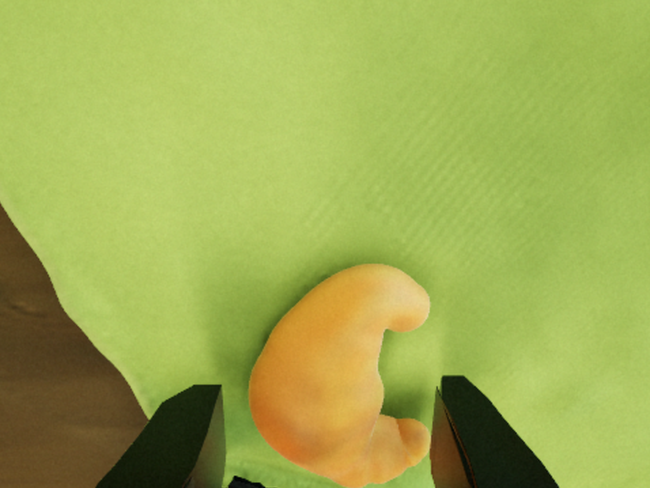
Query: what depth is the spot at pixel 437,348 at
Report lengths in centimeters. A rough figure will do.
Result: 14cm
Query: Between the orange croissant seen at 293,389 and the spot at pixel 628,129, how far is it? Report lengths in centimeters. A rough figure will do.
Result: 10cm
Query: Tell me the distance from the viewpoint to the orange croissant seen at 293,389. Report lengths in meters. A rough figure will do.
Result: 0.11m
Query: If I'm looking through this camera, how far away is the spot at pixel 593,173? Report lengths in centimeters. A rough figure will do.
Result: 12cm
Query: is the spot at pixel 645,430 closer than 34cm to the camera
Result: yes
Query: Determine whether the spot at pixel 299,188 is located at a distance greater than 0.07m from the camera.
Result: yes
